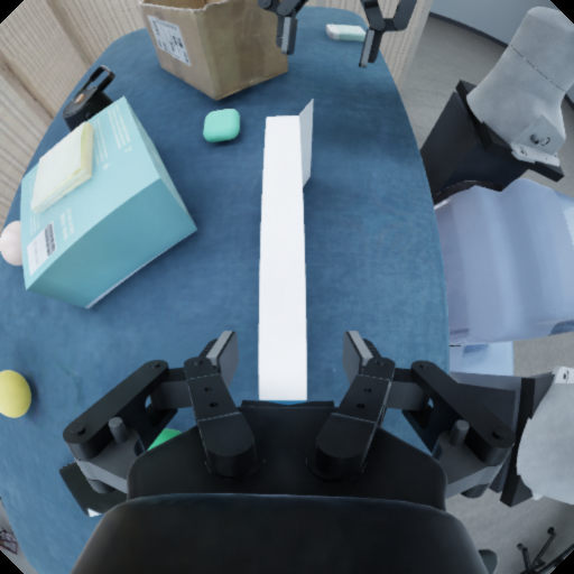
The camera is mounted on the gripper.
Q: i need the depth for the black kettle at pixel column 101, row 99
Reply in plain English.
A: From the lens, the black kettle at pixel column 101, row 99 is about 285 mm away.
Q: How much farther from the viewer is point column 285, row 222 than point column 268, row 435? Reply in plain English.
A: The difference in camera distance, point column 285, row 222 minus point column 268, row 435, is 82 mm.
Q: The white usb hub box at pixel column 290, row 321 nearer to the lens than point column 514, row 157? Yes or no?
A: Yes.
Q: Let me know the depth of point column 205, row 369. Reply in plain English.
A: In camera coordinates, point column 205, row 369 has a depth of 102 mm.
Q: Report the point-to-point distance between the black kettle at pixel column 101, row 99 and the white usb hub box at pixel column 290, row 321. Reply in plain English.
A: The direct distance between the black kettle at pixel column 101, row 99 and the white usb hub box at pixel column 290, row 321 works out to 467 mm.
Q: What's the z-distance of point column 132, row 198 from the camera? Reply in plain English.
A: The distance from the camera to point column 132, row 198 is 174 mm.
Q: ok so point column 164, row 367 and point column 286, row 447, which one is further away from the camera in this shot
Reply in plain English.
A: Of point column 164, row 367 and point column 286, row 447, the one with the larger depth is point column 164, row 367.
